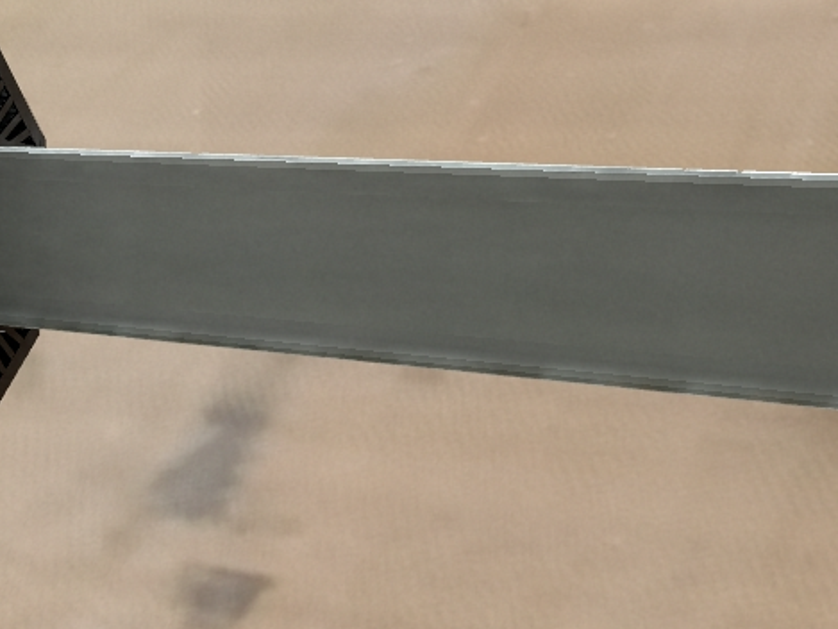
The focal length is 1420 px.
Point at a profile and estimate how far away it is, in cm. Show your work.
Pixel: (658, 270)
Opposite edges: (420, 367), (428, 160)
Apparent size = sqrt((428 - 420)^2 + (367 - 160)^2) = 207 px
Actual size: about 2.0 cm
Depth = focal length * actual size / apparent size = 1420 * 2.0 / 207 = 13.7 cm
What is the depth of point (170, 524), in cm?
32.1
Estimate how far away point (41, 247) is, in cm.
15.8
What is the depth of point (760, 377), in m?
0.12
